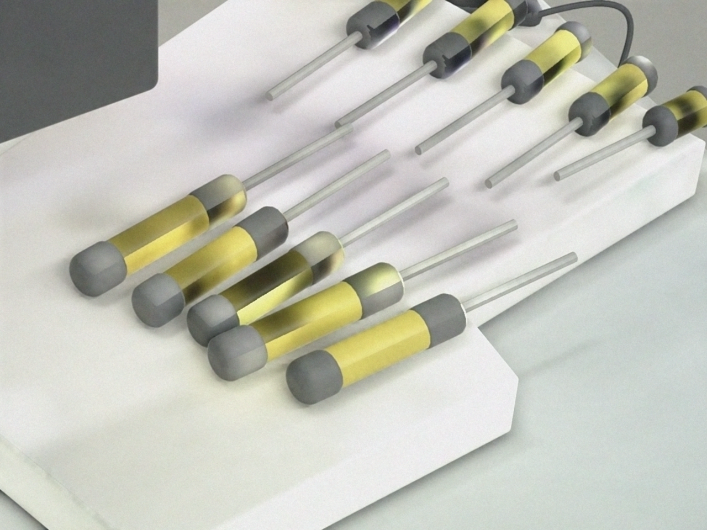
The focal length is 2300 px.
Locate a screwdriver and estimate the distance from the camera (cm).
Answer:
[358,26], 91.0 cm

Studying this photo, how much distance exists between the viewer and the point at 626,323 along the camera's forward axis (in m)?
0.859

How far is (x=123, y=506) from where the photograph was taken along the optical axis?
0.743 metres

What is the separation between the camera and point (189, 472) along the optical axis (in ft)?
2.476

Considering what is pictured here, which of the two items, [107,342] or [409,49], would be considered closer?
[107,342]

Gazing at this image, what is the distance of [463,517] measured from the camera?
0.787 meters

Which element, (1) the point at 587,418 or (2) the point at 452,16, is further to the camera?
(2) the point at 452,16

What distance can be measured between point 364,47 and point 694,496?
0.232m

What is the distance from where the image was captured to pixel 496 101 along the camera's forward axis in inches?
34.95

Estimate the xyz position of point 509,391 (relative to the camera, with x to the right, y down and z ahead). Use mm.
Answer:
(54, 44, 797)

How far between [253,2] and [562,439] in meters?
0.236

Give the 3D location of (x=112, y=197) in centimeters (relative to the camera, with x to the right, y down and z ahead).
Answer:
(-8.9, -2.5, 84.7)

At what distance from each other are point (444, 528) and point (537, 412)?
0.065 metres

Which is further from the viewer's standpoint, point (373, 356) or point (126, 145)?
point (126, 145)

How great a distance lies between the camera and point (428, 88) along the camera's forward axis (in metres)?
0.903

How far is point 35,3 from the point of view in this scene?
2.107 ft

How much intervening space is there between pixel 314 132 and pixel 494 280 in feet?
0.315

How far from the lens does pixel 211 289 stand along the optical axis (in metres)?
0.809
